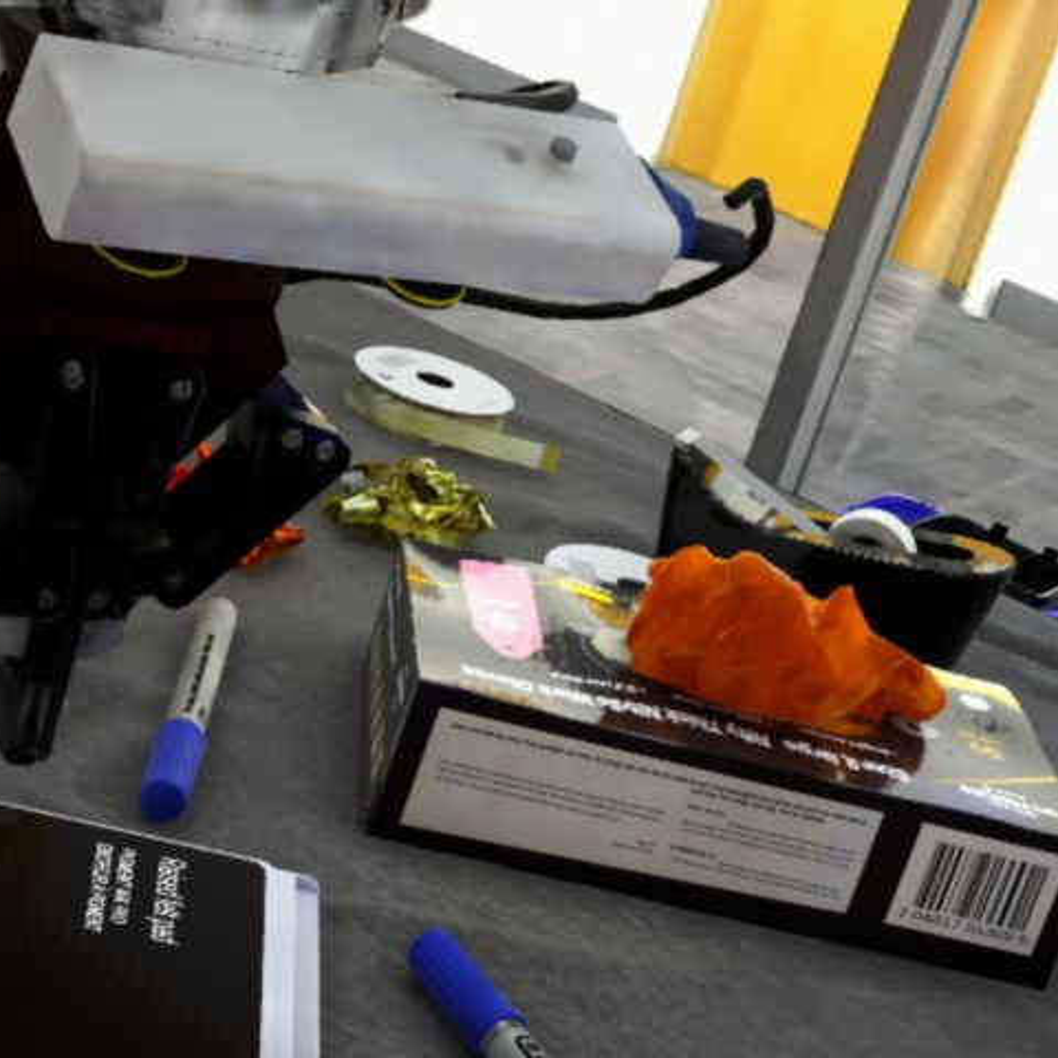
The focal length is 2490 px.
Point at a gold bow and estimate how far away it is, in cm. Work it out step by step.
Position in the image: (455, 510)
Endpoints: (332, 494), (482, 506)
Size in the image = √((482 - 332)² + (506 - 494)²) = 150 px
Real size ≈ 6.5 cm
Depth = focal length × real size / size in the image = 2490 × 6.5 / 150 = 107.9 cm
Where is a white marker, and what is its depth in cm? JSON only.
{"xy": [210, 620], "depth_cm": 90.4}
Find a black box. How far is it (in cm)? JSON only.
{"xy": [737, 816], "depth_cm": 82.8}
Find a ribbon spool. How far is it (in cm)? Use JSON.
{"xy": [463, 417], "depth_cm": 120.9}
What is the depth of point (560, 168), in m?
0.507
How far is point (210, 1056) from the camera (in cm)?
64.1
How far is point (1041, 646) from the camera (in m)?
1.199
